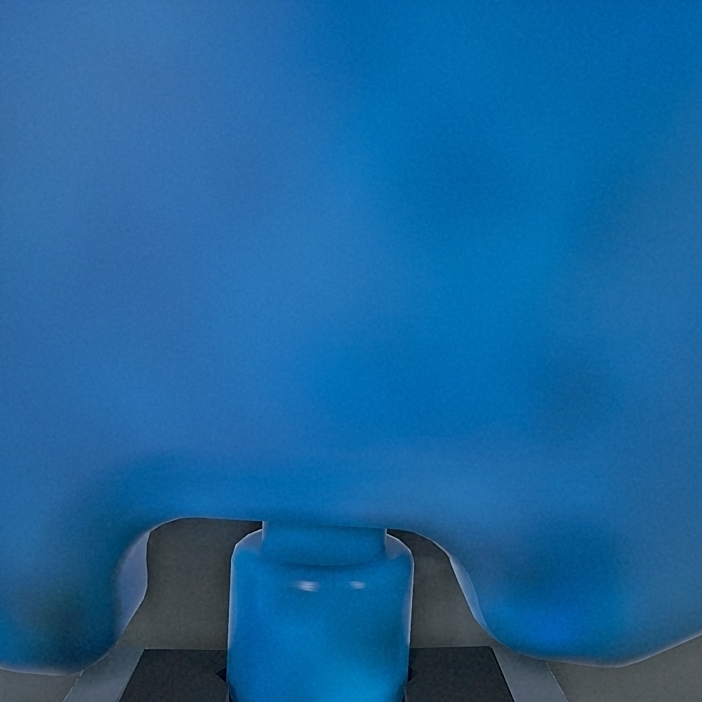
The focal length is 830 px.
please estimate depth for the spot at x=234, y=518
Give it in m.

0.072 meters

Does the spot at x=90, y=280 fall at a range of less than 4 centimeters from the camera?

no

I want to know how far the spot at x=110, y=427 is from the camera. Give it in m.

0.068 meters

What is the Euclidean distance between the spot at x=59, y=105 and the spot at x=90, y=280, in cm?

1.4 centimeters

